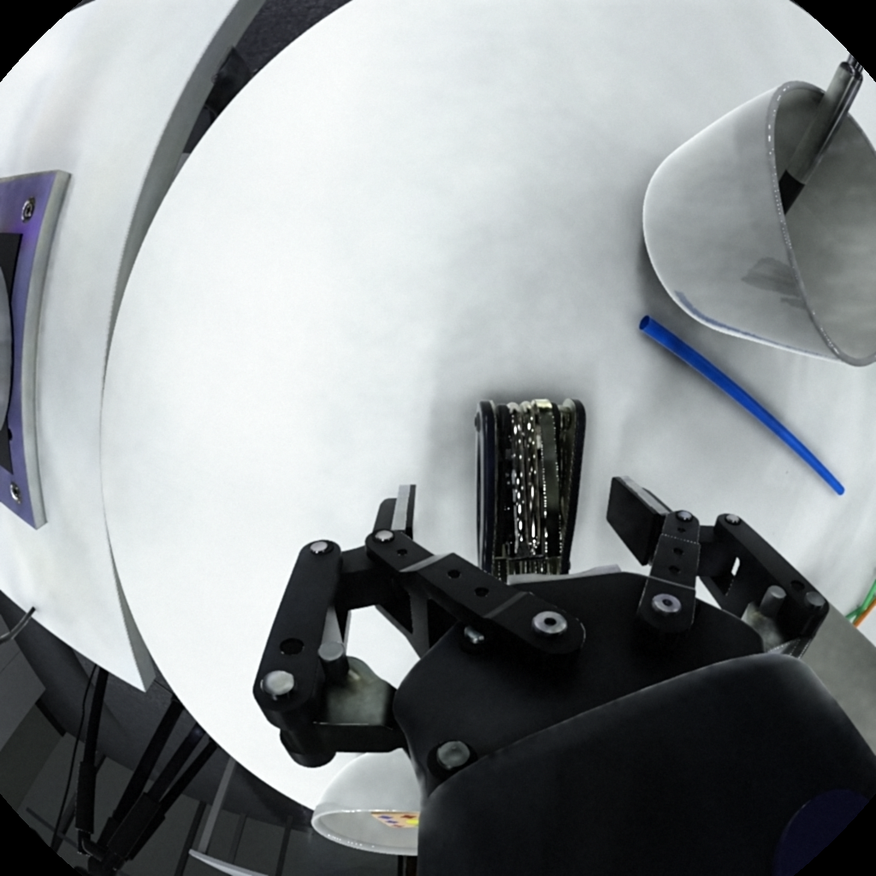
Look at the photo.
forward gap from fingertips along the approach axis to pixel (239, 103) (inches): 0.5
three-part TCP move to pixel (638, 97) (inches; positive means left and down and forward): [-2.7, -7.8, +0.5]
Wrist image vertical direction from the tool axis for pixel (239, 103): up
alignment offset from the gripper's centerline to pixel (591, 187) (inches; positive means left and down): [-1.4, -5.4]
